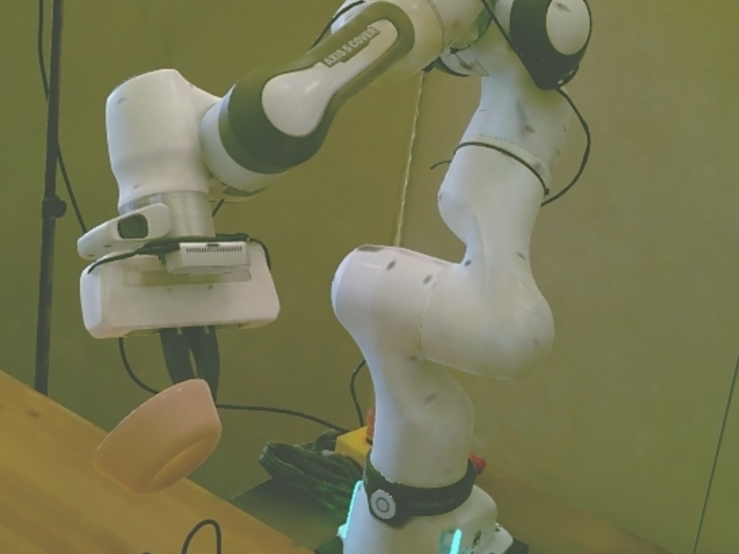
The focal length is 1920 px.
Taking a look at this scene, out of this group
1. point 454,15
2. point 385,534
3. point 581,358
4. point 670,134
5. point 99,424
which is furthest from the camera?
point 99,424

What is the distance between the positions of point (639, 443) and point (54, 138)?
33.31 inches

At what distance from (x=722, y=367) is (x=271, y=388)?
73.0 centimetres

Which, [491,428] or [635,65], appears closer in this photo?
[635,65]

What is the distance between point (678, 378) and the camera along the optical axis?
243.7 centimetres

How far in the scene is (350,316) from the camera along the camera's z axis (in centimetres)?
210.7

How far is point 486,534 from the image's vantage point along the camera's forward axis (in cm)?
227.8

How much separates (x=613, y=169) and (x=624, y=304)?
0.576 ft

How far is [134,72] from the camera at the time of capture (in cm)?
267.8

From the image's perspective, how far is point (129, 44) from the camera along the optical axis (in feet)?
8.736

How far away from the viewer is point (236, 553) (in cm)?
196.4

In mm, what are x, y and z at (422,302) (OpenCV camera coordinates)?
(57, 28, 2062)

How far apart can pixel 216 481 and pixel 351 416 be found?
25.0cm

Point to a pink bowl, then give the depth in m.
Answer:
[178,412], 1.729 m

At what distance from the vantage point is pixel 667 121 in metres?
2.357

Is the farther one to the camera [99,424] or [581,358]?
[99,424]

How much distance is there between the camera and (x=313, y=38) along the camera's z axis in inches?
102.47

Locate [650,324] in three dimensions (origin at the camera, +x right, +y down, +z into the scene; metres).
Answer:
(0.358, 0.060, 2.446)
